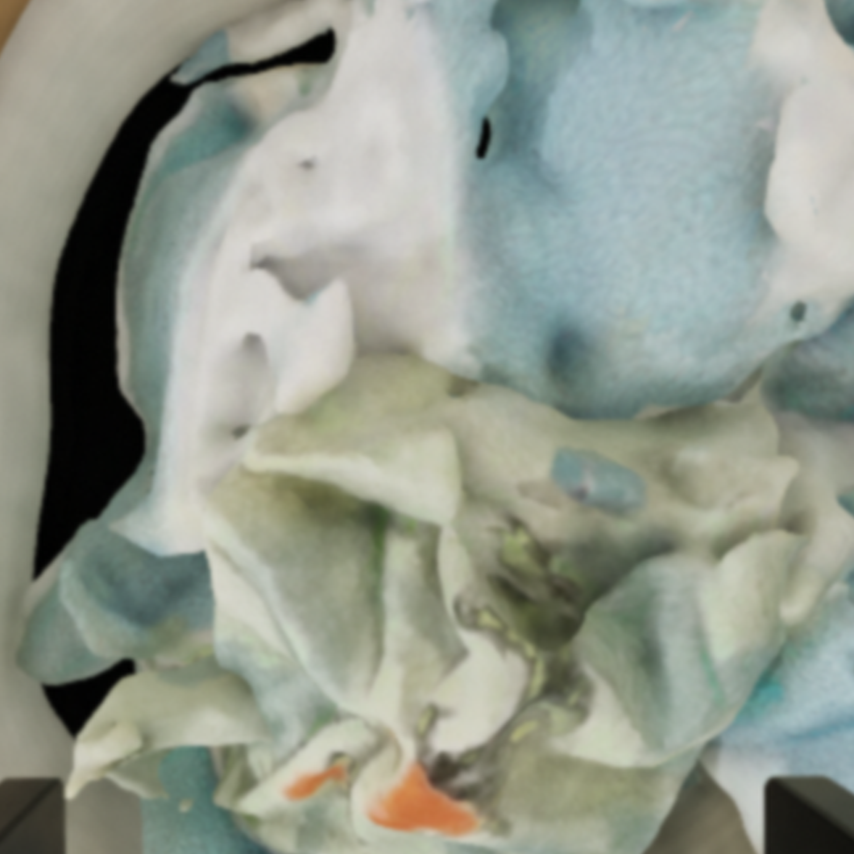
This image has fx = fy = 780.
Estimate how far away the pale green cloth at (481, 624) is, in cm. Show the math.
True span: about 14.6 cm
Endpoints: (203, 529), (737, 713)
Span in pixels = sqrt((737 - 203)^2 + (713 - 529)^2) = 565 px
Depth = focal length * true span / span in pixels = 780 * 14.6 / 565 = 20.2 cm
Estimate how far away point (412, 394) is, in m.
0.218
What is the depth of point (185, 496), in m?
0.244
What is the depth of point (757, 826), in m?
0.240
